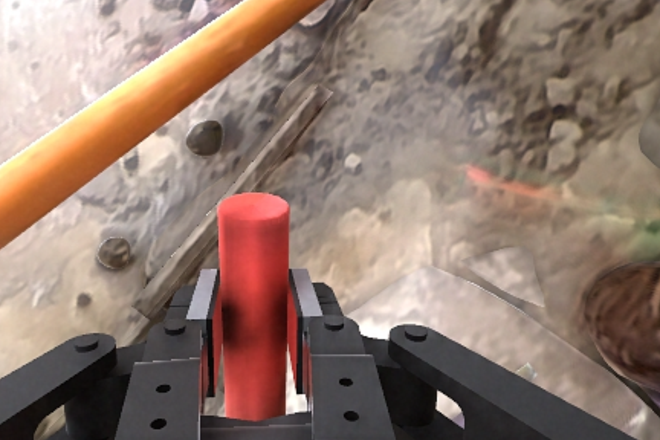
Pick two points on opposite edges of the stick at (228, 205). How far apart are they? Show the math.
Actual span ≈ 49.1 cm
Edge pixels: (140, 312), (326, 88)
Span in pixels = √((326 - 140)² + (312 - 88)²) = 291 px
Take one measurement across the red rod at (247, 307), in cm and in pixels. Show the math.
Actual span ≈ 1.9 cm
Edge pixels: (221, 307), (286, 307)
Span in pixels = 286 - 221 = 65 px
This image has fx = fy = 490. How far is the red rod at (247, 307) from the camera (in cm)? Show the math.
Depth = focal length × actual span / span in pixels = 490 × 1.9 / 65 = 14.3 cm
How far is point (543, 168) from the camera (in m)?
0.69
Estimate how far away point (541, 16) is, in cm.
82.2
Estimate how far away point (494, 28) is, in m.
0.82
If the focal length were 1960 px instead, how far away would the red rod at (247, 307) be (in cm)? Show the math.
Depth = focal length × actual span / span in pixels = 1960 × 1.9 / 65 = 57.3 cm
